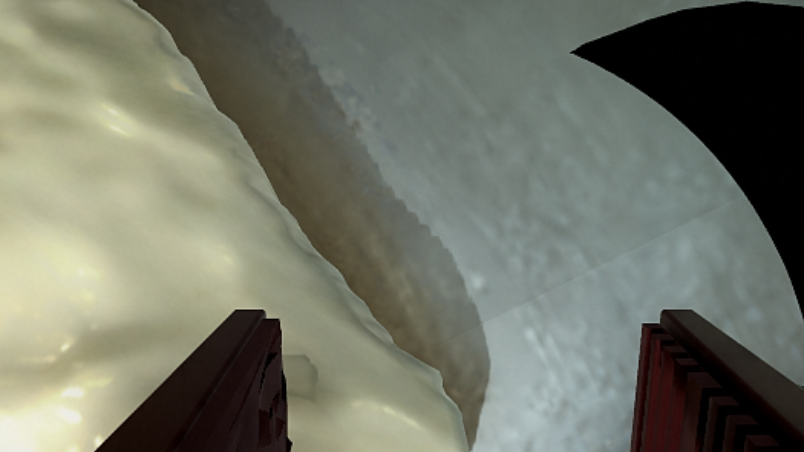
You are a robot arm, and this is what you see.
can u tell if the spot at x=140, y=396 is left or right of gripper
Answer:
left
what in-plane offset gets the end effector aligned with the spot at x=89, y=20 in the wrist cam view
Report lengths in centimetres. Leave out the unit. Positive means right and up.
Answer:
[-9.8, 5.4]
In the direction the gripper is pointing, how far off is the spot at x=140, y=396? Report lengths in centimetres. Leave out the unit.
Answer:
8.2
